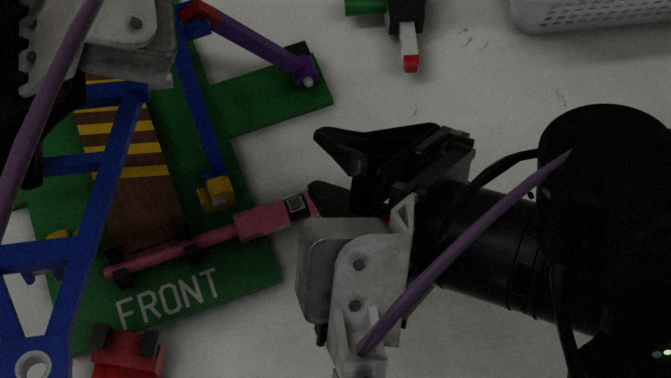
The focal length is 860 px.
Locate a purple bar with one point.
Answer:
(271, 50)

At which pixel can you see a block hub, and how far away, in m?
(411, 53), 0.676 m

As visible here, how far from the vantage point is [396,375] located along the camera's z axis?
60.5 centimetres

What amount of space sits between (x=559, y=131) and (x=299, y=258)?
0.417 feet

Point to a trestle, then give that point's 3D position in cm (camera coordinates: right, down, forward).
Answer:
(111,166), at (-13.2, -1.3, 50.7)

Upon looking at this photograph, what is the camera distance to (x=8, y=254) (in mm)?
476

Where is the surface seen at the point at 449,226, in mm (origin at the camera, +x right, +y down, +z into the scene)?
(54, 18, 405)

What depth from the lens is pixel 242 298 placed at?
0.627m

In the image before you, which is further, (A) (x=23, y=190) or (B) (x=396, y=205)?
(A) (x=23, y=190)

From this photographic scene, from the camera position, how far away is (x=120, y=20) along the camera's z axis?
373 millimetres

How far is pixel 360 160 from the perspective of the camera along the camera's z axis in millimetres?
443

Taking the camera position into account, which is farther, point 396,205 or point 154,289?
point 154,289

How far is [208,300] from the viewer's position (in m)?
0.617

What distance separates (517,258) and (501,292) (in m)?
0.021

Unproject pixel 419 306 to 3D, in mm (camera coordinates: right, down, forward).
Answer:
(61, 86, 625)

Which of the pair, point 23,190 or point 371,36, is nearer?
point 23,190

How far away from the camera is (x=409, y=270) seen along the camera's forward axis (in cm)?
43.6

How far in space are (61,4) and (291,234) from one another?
11.89 inches

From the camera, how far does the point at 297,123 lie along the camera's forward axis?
2.248ft

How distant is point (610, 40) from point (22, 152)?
577 millimetres
